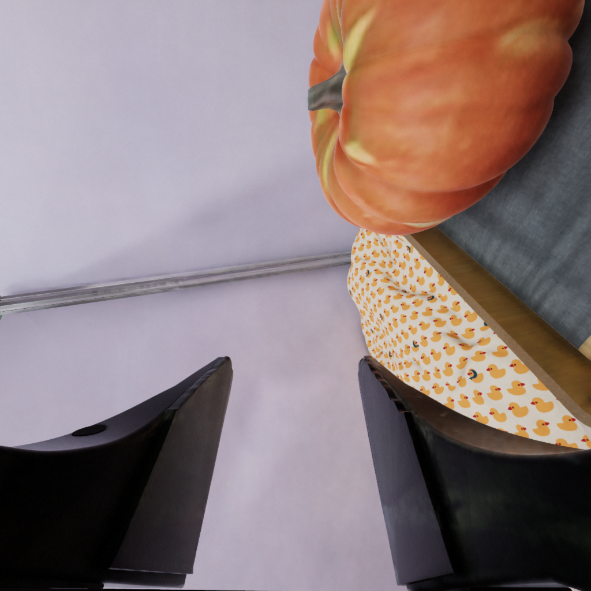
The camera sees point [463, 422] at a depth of 7.5 cm.
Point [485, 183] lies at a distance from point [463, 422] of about 20.3 cm.
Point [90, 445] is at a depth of 5.9 cm.
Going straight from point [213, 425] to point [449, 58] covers 21.0 cm.
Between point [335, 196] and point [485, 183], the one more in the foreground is point [485, 183].
